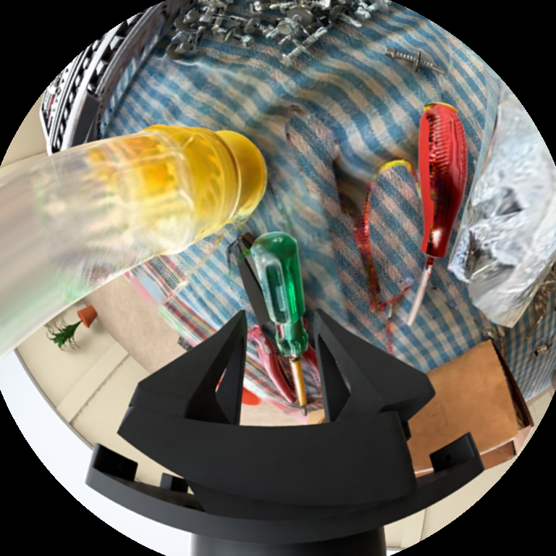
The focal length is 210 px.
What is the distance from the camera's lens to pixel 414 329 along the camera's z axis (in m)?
0.123

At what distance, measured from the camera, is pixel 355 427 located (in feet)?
0.115

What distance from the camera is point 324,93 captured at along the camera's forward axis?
7.2 centimetres

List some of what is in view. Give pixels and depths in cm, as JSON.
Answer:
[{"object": "screwdriver", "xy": [280, 261], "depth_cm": 9.5}, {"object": "red handled pliers", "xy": [246, 274], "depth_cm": 13.0}, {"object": "screw", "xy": [300, 45], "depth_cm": 5.1}]

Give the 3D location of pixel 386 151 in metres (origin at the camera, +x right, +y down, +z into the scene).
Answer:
(0.053, -0.062, 0.078)

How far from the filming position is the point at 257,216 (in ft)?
0.389

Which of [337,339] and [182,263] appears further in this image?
[182,263]

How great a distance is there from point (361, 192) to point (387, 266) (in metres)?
0.045

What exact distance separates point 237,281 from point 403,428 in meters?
0.133

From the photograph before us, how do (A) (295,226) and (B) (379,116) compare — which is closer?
(B) (379,116)

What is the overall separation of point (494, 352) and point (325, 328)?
0.477 feet

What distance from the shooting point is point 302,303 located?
0.373ft

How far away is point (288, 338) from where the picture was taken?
0.398ft

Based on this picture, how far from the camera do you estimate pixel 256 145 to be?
0.316ft

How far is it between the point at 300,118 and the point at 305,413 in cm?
24.5

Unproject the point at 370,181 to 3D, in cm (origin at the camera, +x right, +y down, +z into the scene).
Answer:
(4.7, -4.9, 8.9)

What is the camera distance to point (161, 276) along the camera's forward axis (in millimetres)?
175

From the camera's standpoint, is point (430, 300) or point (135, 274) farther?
point (135, 274)
